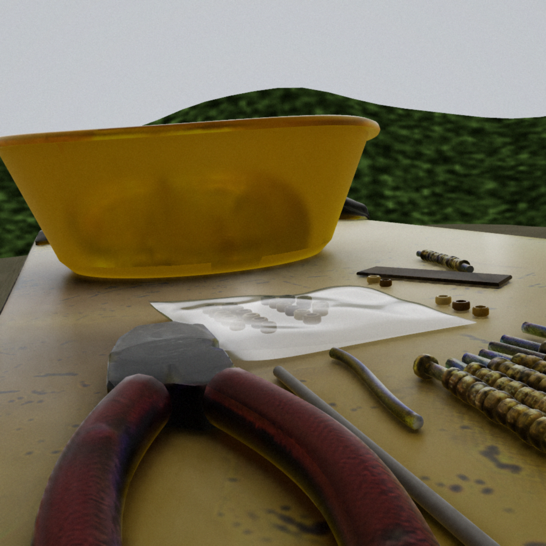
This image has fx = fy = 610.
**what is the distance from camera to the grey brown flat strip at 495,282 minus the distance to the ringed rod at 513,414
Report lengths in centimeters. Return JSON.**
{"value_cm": 15.0}

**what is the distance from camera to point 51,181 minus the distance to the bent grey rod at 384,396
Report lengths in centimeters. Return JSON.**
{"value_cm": 20.1}

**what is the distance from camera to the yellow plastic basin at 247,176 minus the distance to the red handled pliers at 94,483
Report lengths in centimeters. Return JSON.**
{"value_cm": 24.4}

